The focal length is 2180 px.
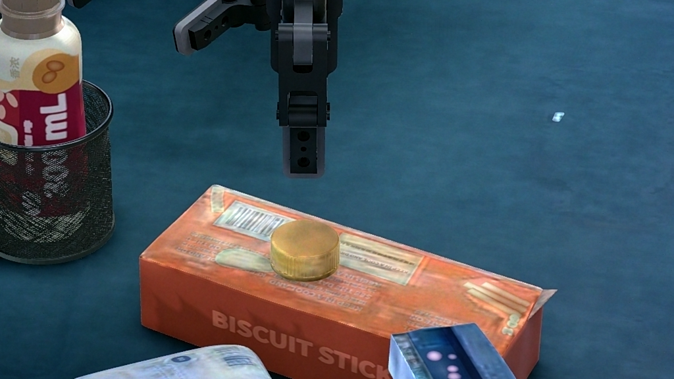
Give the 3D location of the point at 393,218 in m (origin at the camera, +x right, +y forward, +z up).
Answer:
(0.036, 1.380, -0.018)

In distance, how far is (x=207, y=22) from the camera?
130.7cm

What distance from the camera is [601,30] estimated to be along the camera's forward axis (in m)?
1.594

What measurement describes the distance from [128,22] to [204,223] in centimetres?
34.8

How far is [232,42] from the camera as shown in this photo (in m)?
1.568

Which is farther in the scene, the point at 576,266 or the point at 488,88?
the point at 488,88

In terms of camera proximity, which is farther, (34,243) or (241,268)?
(34,243)

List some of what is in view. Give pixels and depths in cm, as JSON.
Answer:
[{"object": "black pen holder", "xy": [22, 251], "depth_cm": 132.7}]

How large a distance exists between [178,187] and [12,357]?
0.200 meters

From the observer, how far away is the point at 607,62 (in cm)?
155.4

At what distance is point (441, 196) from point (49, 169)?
262 mm

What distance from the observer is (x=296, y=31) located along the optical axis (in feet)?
3.504

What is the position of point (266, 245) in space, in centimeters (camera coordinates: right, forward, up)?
(-4.1, 126.2, -3.3)

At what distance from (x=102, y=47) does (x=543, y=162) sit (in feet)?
1.105

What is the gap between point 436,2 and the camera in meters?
1.626

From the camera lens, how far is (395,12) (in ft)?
5.286

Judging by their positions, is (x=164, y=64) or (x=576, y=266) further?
(x=164, y=64)

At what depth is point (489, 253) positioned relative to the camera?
1349 millimetres
